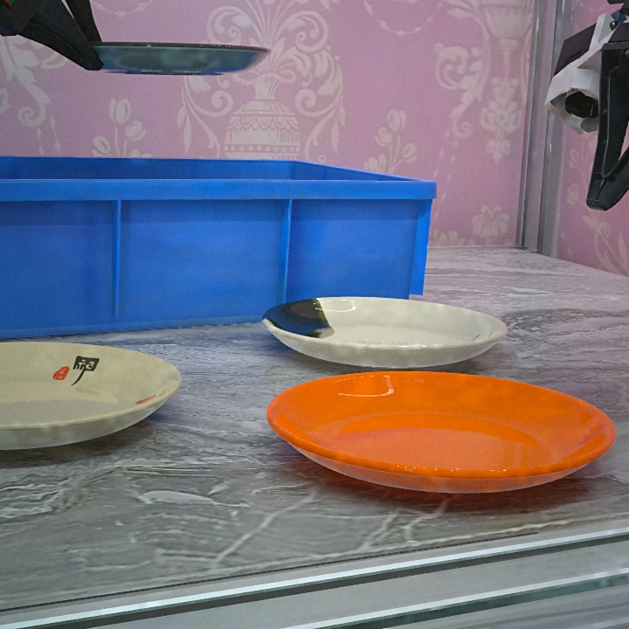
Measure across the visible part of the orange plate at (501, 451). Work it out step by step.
Real size ≈ 14.3 cm
Edge pixels: (266, 418), (613, 445)
Size in the image = √((613 - 266)² + (445 - 418)²) = 348 px
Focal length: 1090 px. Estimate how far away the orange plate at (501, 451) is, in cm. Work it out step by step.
Distance = focal length · real size / size in the image = 1090 · 14.3 / 348 = 44.8 cm
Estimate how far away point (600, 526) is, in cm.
41.1
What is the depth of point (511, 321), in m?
0.792
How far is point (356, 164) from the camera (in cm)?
115.0
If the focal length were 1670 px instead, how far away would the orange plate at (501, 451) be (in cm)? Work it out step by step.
Distance = focal length · real size / size in the image = 1670 · 14.3 / 348 = 68.6 cm
